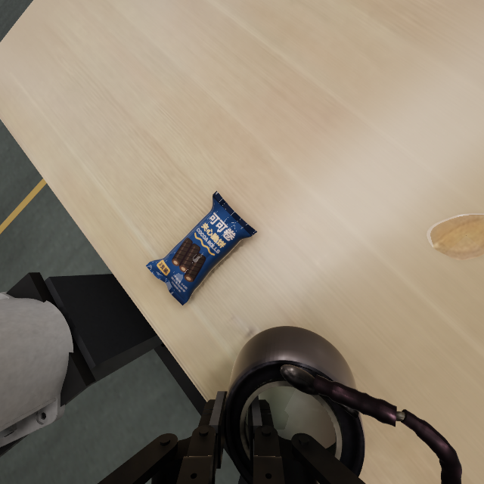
From the hand's current position, the blue snack packet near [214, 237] is to the left.
The end-effector-frame vertical offset from the gripper line to the blue snack packet comes out to 12.6 centimeters up.
For the fingertips to be even with the blue snack packet, the arm must advance 7.9 centimeters.
